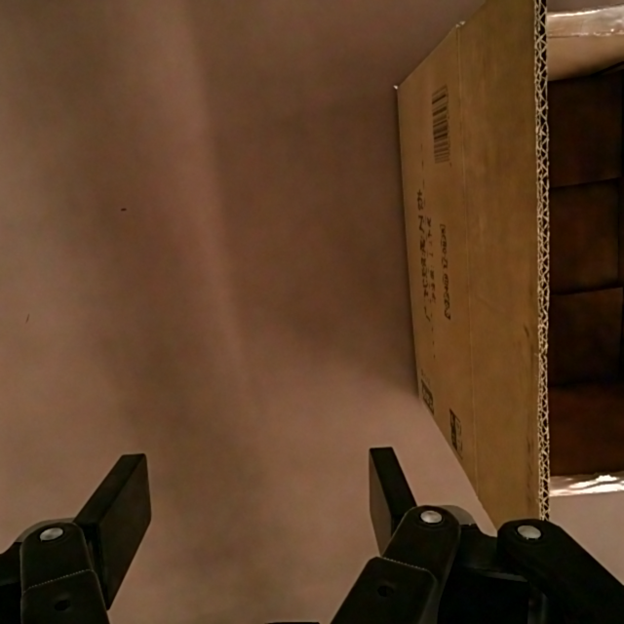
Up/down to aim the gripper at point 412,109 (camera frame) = Up
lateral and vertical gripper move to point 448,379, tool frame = Right by 140 millimeters and down by 61 millimeters
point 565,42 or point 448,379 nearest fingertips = Point 448,379
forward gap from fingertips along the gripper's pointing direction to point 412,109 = 350 millimeters
